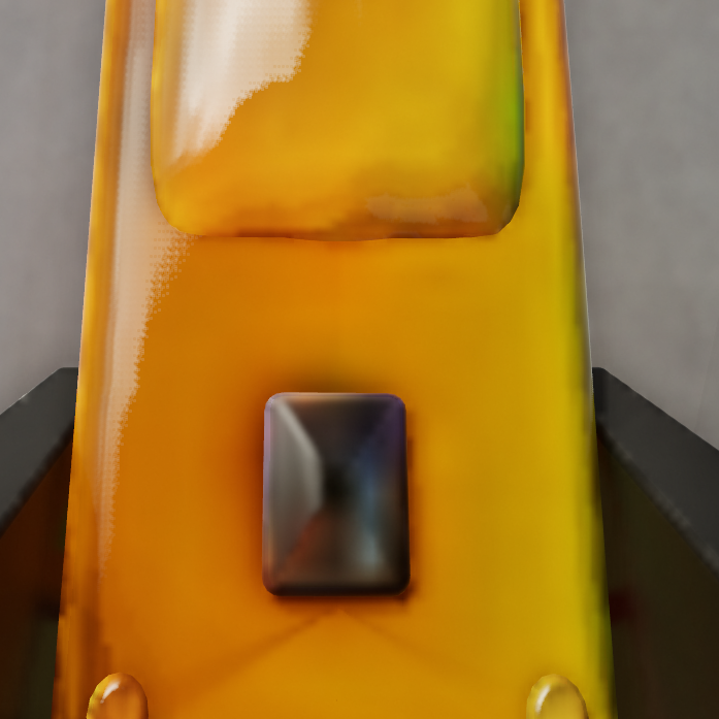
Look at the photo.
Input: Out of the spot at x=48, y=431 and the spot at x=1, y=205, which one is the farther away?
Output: The spot at x=1, y=205.
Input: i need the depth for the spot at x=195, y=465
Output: About 0.097 m.
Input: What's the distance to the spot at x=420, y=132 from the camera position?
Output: About 0.102 m.
